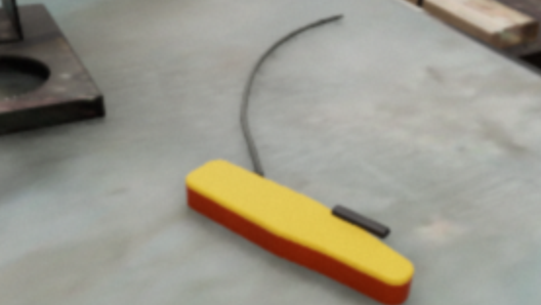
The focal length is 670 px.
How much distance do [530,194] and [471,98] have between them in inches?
4.46

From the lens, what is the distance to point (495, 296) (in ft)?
0.944

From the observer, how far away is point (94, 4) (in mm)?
566

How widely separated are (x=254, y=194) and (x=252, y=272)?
0.132ft

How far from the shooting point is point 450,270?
302 millimetres

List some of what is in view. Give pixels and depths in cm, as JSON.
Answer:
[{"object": "black soldering iron stand", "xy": [12, 55], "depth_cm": 44.7}]

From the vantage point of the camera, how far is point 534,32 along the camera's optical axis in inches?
29.57

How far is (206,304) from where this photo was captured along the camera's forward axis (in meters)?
0.285

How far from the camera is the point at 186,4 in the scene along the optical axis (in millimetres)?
576

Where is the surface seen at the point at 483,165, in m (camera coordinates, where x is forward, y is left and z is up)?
(0.379, -0.124, -0.007)

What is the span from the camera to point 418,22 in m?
0.568

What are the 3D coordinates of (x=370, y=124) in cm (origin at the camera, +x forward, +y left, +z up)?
(41.7, -6.3, 1.8)

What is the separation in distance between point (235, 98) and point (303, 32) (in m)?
0.125

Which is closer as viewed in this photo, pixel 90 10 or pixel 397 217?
pixel 397 217

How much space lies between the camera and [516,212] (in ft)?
1.119

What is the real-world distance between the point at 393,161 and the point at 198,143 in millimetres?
111
